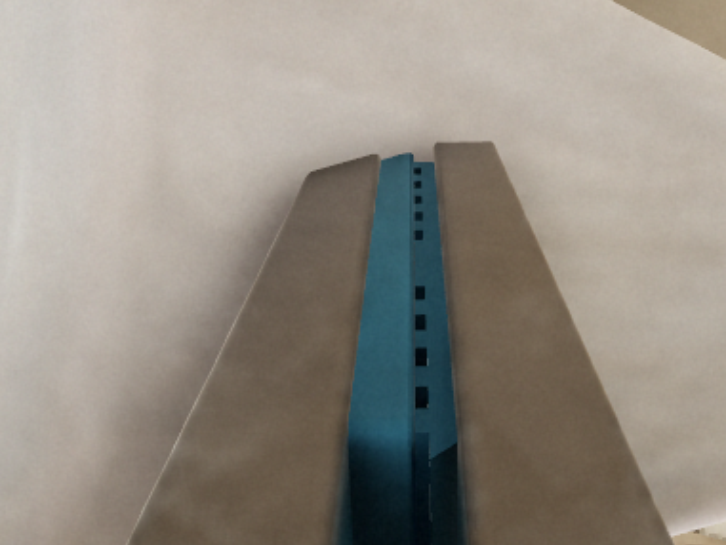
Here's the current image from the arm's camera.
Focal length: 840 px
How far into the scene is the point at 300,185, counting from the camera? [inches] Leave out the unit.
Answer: 2.8
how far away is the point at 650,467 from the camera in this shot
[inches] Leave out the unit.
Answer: 4.7
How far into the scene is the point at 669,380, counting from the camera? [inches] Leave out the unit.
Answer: 4.4
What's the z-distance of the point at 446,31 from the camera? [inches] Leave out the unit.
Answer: 3.4
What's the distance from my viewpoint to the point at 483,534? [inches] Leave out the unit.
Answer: 1.2
